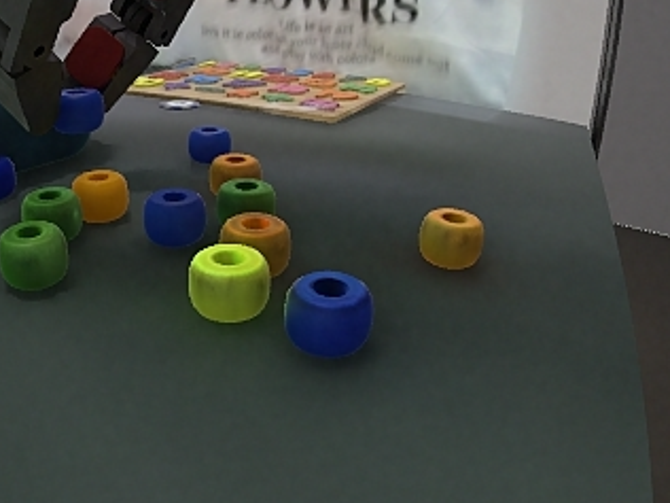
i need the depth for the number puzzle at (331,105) About 0.496 meters
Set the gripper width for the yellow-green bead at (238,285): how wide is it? About 0.027 meters
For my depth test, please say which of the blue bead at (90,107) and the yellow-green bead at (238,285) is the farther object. The blue bead
